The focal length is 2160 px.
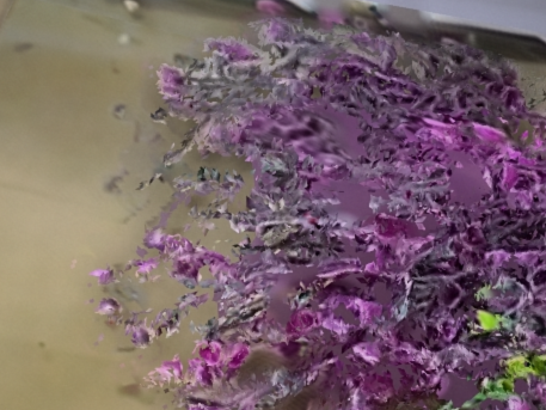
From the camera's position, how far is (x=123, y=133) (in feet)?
2.758

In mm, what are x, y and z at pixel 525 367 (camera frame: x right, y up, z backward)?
(81, -52, -696)

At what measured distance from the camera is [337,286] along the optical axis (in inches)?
29.24

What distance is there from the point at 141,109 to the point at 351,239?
139 mm

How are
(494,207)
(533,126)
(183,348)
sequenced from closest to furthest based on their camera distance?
1. (494,207)
2. (183,348)
3. (533,126)

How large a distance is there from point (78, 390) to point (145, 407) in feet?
0.082

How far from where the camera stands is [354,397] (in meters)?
0.716

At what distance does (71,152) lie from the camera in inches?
32.82

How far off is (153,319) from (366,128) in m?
0.104

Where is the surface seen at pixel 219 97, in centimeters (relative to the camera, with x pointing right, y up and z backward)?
(-2.1, 4.2, -83.4)

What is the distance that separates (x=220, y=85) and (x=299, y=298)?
0.488 ft

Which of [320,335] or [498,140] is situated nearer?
[320,335]

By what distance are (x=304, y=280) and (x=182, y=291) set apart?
0.055 metres

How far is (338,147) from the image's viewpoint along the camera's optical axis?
0.802 metres

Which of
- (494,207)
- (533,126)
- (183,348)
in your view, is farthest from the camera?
(533,126)

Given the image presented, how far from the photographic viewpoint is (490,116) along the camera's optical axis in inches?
32.79

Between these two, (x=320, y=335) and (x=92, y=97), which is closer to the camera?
(x=320, y=335)

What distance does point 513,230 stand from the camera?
0.723 m

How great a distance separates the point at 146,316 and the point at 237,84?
11.0 centimetres

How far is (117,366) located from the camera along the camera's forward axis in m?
0.762

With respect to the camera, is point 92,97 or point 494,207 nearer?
point 494,207

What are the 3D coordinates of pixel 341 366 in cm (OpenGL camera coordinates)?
(2.3, -5.4, -72.6)

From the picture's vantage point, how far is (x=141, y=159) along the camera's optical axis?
831mm
